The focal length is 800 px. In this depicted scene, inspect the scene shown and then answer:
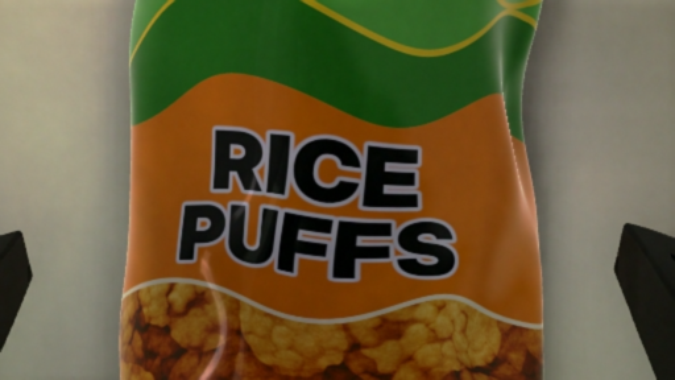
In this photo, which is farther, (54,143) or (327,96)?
(54,143)

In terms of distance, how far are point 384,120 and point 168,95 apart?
42 mm

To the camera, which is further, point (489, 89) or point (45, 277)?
point (45, 277)

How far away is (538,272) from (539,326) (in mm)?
11

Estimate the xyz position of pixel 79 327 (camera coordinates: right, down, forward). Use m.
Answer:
(-0.059, 0.031, 0.183)

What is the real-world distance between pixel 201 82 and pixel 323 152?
0.089ft

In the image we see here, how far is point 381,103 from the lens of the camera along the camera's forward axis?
0.135 metres

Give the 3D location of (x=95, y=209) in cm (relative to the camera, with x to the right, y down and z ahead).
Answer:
(-5.5, 0.4, 18.4)

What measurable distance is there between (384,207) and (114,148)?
76mm

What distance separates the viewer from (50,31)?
0.184m

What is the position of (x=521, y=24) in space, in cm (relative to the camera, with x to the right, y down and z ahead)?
(3.7, -3.3, 16.2)

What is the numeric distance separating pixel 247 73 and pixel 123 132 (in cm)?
5.7

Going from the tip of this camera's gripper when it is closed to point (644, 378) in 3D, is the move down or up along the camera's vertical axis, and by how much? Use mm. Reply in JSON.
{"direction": "down", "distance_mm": 31}

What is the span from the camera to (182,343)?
0.475ft

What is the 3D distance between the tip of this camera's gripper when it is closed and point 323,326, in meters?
0.017

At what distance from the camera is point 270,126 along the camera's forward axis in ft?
0.451

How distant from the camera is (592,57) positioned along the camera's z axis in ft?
0.604

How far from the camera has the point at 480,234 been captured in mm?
142

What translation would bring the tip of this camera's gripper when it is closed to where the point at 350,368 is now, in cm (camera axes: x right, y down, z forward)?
(0.4, 1.9, 1.0)

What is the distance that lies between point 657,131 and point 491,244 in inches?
2.55

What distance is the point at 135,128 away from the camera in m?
0.156

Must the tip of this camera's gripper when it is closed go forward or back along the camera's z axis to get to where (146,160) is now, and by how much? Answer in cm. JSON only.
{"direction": "forward", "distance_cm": 2.4}

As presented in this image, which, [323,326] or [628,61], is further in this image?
[628,61]

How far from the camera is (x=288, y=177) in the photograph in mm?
137

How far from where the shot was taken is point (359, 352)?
137mm
